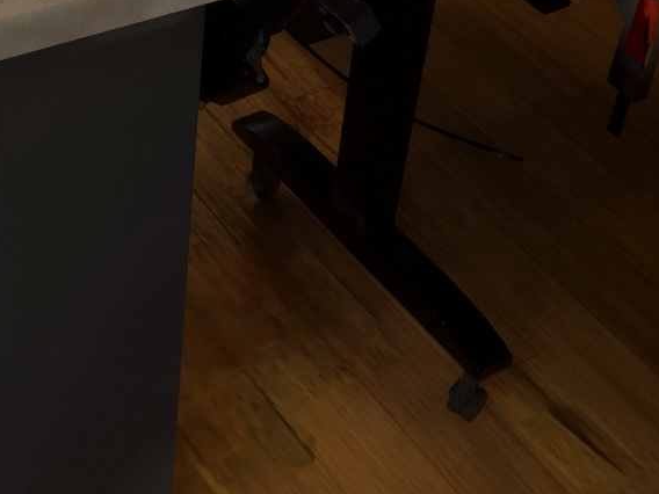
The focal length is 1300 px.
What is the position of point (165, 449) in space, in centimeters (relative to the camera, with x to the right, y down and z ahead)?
(-17.9, 22.1, 141.4)

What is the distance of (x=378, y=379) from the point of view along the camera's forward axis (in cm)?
192.2

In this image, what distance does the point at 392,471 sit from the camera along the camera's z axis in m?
1.803

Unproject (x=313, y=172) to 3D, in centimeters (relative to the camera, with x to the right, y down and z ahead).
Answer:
(-2.4, -11.3, 197.5)

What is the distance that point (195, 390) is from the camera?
1.862 meters

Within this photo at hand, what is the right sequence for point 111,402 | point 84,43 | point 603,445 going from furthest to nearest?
point 603,445 → point 111,402 → point 84,43

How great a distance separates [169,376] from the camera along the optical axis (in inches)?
52.44

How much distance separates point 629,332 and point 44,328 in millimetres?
1149

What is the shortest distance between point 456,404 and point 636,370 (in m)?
0.318

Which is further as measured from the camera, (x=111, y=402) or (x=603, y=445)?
(x=603, y=445)

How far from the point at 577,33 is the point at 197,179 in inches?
35.95

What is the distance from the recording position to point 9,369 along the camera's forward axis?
46.29 inches

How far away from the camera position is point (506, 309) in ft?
6.771

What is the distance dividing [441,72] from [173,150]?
145.4cm

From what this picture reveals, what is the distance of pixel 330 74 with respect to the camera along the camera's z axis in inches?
96.96

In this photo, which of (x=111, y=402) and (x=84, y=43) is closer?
(x=84, y=43)

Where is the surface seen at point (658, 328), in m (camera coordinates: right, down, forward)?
(0.511, 0.128, 2.074)

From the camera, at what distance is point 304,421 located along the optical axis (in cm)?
184.7

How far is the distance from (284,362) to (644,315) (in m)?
0.587

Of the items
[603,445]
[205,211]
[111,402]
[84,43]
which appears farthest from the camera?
[205,211]

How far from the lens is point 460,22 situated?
2645 millimetres

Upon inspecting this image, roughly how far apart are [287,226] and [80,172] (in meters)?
1.078
